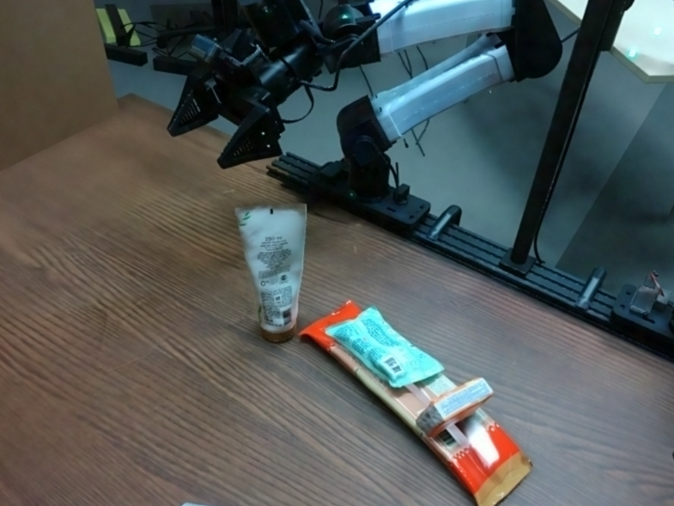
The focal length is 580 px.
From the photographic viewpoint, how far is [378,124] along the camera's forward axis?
824mm

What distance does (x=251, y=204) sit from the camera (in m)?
0.965

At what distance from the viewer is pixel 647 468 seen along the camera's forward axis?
0.626m

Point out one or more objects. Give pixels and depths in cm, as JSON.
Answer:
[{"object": "white tube", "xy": [269, 254], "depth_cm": 65.8}, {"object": "green wet wipes packet", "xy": [385, 341], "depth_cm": 69.3}]

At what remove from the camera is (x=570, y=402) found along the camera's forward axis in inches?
27.14

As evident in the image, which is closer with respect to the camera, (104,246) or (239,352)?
(239,352)

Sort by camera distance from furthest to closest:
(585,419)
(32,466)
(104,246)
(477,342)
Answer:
1. (104,246)
2. (477,342)
3. (585,419)
4. (32,466)

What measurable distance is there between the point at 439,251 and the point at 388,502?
0.400 m

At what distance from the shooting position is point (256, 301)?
27.91 inches

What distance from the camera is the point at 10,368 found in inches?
27.92

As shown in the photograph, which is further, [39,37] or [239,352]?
[39,37]

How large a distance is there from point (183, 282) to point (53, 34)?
0.507 meters

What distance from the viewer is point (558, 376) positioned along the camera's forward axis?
0.718 meters

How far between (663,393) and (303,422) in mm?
443

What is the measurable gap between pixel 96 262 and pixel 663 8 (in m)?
1.877

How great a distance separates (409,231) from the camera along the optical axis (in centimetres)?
89.6

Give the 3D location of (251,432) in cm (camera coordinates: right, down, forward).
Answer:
(-9.5, 19.9, 65.1)

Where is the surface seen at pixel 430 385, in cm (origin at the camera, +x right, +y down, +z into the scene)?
(10.9, 15.4, 67.1)
